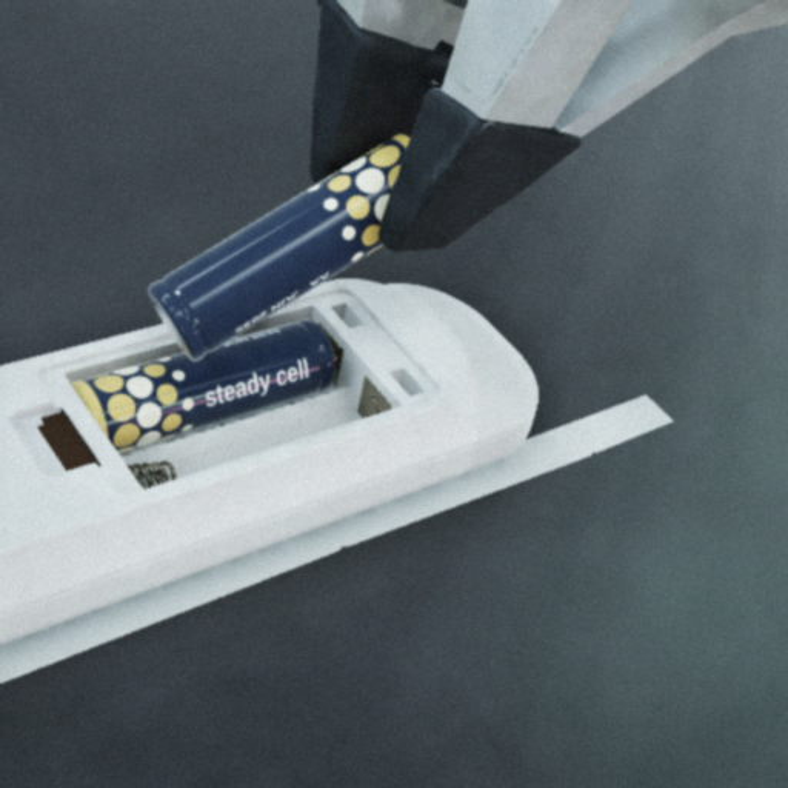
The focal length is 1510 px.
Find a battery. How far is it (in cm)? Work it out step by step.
Location: (328, 245)
Edges: (274, 210), (319, 284)
Apparent size = √((319 - 274)² + (284 - 210)²) = 87 px
Real size ≈ 1.4 cm
Distance = focal length × real size / apparent size = 1510 × 1.4 / 87 = 24.3 cm
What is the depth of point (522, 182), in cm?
23.7
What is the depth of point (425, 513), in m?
0.279
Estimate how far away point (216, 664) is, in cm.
24.5
